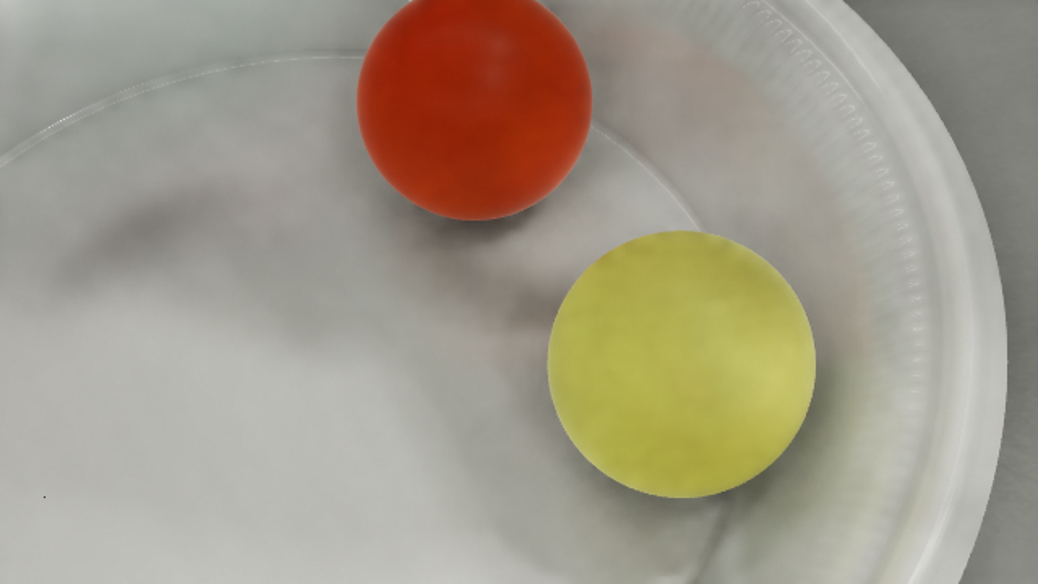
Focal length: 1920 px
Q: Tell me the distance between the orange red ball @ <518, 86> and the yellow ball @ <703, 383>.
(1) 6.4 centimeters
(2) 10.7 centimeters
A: 1
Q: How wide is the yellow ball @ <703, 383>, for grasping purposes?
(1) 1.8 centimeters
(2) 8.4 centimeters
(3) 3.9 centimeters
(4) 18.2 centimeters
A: 3
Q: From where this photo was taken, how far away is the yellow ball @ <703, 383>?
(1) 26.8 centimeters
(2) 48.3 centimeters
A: 1
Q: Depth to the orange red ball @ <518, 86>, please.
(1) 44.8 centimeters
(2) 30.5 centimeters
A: 2
